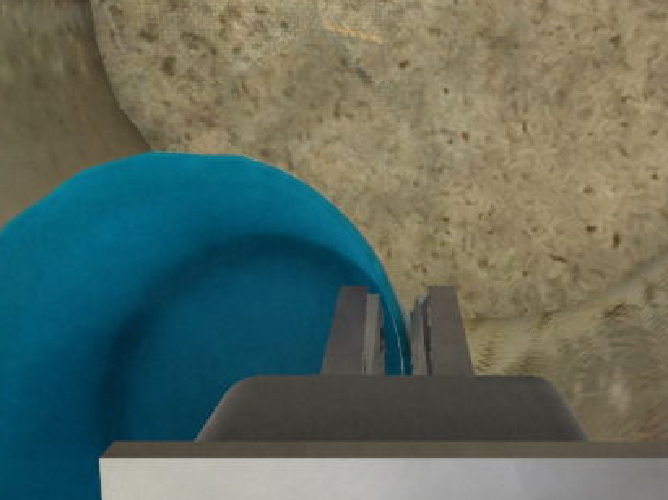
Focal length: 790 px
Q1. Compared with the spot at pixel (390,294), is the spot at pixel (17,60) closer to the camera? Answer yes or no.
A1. No.

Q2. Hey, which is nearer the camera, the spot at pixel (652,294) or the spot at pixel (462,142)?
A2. The spot at pixel (652,294).

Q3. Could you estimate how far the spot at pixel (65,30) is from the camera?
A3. 37.0 cm.

